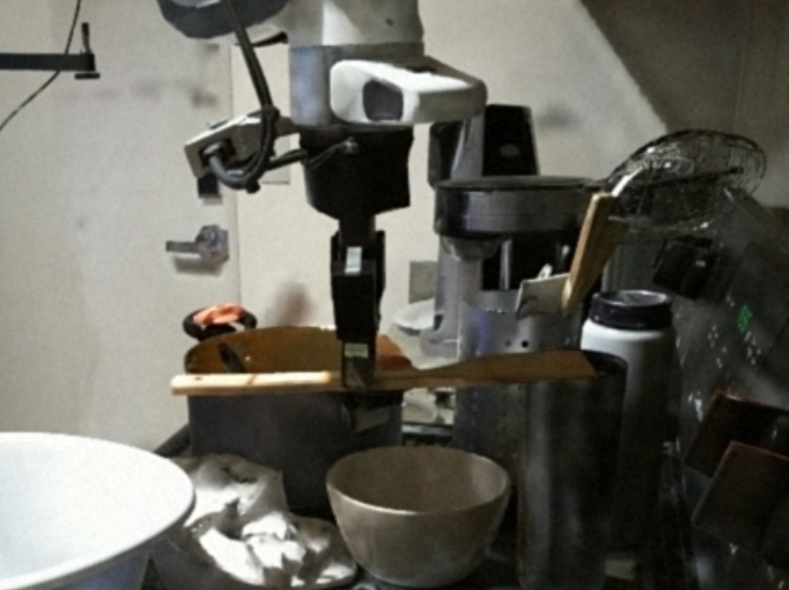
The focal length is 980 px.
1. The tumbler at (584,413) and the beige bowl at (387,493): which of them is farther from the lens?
The beige bowl.
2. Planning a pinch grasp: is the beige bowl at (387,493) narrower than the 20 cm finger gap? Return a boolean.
True
